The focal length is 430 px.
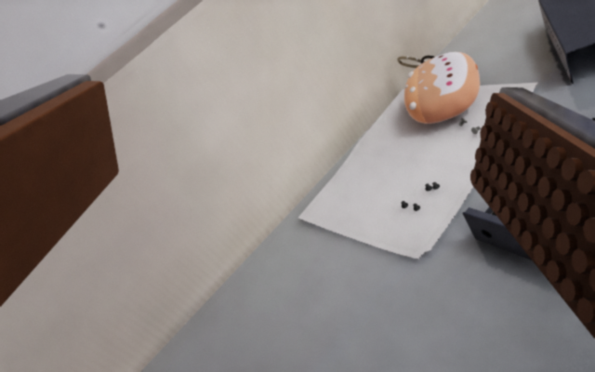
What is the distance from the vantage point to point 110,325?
346mm

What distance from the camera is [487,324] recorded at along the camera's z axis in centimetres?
22.3

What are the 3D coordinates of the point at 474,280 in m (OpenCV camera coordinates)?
(0.101, 0.054, 0.244)

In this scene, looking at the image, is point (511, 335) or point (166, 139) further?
point (166, 139)

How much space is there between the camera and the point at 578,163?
0.058 metres

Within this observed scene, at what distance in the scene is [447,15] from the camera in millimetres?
465

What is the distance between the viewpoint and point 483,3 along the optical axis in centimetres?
49.0

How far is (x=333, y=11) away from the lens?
389 millimetres

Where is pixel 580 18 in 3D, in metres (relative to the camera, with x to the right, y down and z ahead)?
(0.206, -0.122, 0.314)

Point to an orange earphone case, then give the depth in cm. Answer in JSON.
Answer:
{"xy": [453, 95], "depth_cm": 33.1}

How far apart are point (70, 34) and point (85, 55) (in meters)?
0.016

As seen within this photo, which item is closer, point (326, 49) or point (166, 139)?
point (166, 139)

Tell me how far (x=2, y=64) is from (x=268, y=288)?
239 millimetres

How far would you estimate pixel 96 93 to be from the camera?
8.2 centimetres

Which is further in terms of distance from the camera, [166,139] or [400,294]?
[166,139]

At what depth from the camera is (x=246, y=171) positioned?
380 mm

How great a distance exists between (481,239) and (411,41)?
26.2 cm

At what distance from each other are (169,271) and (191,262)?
0.019 m
